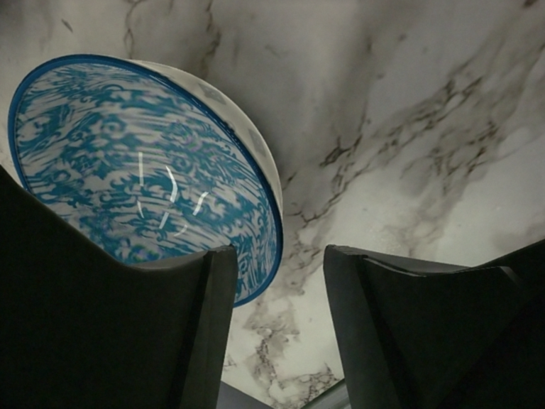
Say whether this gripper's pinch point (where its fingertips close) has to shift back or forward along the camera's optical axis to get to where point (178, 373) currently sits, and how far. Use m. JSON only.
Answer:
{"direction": "back", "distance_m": 0.059}

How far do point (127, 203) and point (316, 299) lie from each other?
131 mm

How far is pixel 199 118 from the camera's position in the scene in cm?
15.0

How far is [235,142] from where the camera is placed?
101mm

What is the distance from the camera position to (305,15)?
128 mm

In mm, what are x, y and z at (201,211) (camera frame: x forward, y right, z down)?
(183, -38, 4)

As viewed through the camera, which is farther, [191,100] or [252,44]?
[252,44]

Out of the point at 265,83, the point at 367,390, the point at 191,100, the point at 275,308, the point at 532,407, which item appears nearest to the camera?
the point at 532,407

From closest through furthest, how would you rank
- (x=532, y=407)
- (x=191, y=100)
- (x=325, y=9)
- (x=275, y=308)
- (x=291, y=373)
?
(x=532, y=407) → (x=191, y=100) → (x=325, y=9) → (x=275, y=308) → (x=291, y=373)

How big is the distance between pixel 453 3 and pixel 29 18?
0.189m

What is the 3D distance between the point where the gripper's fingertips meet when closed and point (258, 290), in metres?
0.035

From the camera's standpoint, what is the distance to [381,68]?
0.131 m

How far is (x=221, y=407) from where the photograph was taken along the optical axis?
1.205 ft

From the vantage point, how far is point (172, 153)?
171mm

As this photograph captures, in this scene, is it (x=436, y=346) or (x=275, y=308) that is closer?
(x=436, y=346)

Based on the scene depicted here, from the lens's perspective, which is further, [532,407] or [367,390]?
[367,390]

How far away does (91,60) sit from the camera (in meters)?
0.100

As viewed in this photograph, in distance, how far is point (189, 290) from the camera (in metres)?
0.067

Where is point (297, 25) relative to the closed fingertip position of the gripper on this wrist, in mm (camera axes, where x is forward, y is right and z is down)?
(14, 5, -81)

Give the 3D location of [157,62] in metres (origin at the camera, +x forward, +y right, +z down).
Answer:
(0.158, -0.054, -0.067)

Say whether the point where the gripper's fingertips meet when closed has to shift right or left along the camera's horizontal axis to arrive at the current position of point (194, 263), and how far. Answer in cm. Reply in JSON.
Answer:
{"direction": "left", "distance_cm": 2.1}

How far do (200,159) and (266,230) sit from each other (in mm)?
51

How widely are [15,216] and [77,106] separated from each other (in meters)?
0.141

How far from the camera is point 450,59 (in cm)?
12.2

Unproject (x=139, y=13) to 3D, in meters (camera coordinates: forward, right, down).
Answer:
(0.147, -0.058, -0.084)

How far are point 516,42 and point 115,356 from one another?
14.5 centimetres

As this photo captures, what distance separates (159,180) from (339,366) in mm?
195
